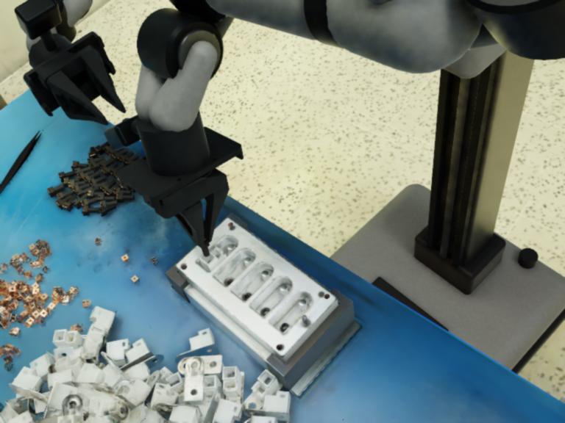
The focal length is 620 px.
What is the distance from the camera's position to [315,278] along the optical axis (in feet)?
2.279

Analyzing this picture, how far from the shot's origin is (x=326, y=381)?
625 millimetres

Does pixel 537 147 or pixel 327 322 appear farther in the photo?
pixel 537 147

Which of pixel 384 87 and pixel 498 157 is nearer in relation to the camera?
pixel 498 157

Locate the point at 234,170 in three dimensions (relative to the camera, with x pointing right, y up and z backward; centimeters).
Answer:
(-15.2, 12.9, -195.6)

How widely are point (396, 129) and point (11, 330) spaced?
1472 mm

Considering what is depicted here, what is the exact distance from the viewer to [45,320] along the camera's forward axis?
714mm

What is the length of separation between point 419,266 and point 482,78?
633 mm

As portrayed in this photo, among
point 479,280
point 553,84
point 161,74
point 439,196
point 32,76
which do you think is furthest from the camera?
point 553,84

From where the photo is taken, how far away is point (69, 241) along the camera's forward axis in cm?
77.5

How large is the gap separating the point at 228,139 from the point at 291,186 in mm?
1303

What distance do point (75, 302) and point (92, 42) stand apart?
1.022ft

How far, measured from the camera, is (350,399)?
611 mm

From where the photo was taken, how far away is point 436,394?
0.602 metres

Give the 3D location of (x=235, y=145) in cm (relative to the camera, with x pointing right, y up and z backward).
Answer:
(-4.3, 6.2, -57.7)

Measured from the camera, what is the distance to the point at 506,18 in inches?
12.27

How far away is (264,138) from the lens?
201.7cm
